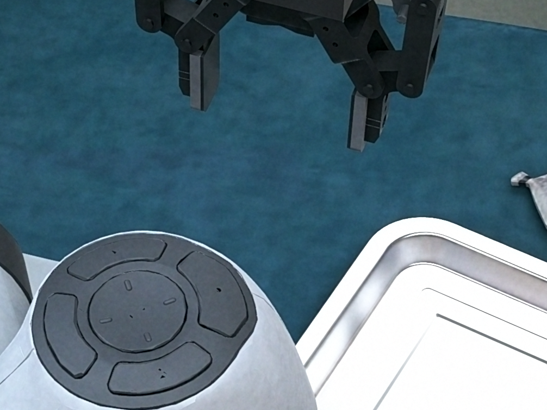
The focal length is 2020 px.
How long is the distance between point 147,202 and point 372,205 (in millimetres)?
145

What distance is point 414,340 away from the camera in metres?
1.230

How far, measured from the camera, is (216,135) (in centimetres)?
134.4

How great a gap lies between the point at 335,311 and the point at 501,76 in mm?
255

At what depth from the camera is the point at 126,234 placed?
2.189 ft

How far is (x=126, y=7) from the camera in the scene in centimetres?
142.5

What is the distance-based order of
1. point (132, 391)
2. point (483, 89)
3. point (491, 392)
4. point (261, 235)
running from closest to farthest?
point (132, 391) → point (491, 392) → point (261, 235) → point (483, 89)

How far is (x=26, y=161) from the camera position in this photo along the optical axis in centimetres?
132.5

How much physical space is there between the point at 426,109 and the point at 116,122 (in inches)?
8.19

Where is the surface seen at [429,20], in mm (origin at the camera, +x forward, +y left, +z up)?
(848, -65, 77)

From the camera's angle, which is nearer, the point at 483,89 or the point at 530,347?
the point at 530,347

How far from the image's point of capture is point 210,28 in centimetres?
88.6

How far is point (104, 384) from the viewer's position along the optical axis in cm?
62.9

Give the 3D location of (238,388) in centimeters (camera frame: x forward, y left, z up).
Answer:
(63.9, 1.1, -5.8)

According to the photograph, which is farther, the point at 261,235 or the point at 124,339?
the point at 261,235

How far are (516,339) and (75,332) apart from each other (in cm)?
63.0

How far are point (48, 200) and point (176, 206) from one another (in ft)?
0.272

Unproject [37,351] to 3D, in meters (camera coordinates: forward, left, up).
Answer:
(0.641, 0.075, -0.047)

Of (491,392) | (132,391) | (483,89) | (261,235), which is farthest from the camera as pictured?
(483,89)

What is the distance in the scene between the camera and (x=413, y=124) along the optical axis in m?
1.354

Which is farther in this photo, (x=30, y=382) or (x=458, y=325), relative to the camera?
(x=458, y=325)

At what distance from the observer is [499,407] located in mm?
1198

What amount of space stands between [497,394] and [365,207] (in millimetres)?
167
